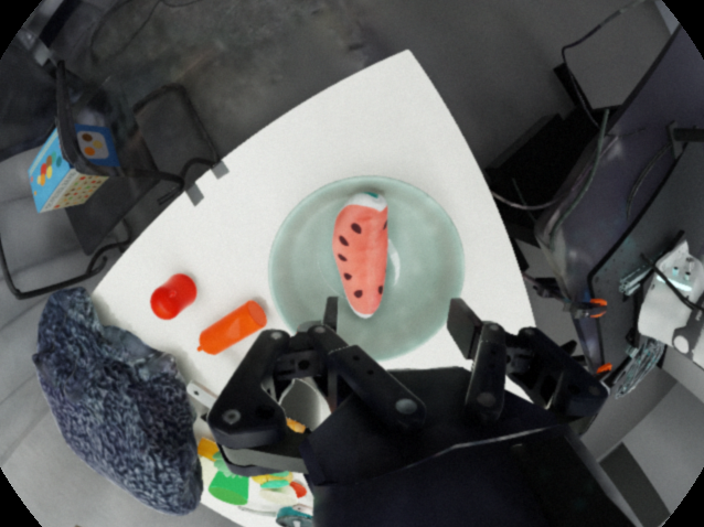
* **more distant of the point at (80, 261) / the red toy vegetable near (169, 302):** The point at (80, 261)
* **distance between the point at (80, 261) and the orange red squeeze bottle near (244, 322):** 110.8 cm
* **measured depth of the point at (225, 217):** 29.4 cm
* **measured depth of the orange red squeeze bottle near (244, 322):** 29.5 cm
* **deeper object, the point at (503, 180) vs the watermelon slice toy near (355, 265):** The point at (503, 180)
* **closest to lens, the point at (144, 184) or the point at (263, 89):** The point at (144, 184)
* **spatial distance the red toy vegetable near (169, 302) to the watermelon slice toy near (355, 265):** 20.9 cm
